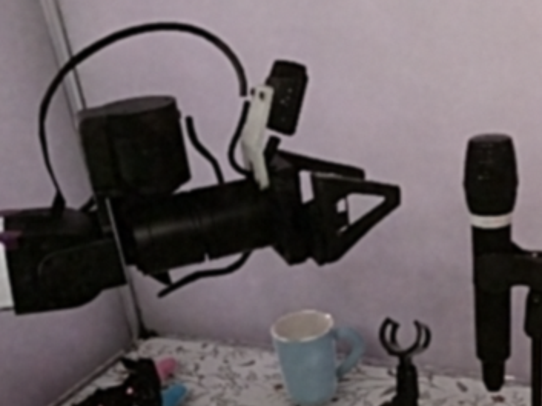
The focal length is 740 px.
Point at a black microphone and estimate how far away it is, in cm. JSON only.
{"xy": [489, 196], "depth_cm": 59.1}
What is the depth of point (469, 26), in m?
0.853
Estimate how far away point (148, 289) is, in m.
1.257
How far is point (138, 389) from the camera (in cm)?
78.0
